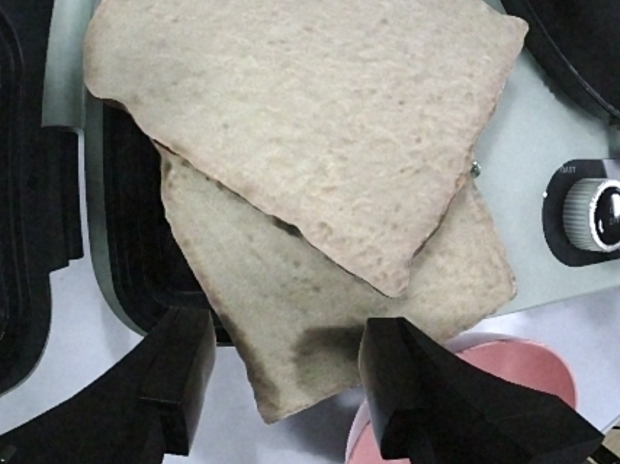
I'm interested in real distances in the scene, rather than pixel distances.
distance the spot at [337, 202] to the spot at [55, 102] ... 10.9 centimeters
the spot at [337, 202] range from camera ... 10.8 centimeters
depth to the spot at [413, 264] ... 12.8 centimeters
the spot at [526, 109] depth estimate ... 14.3 centimeters
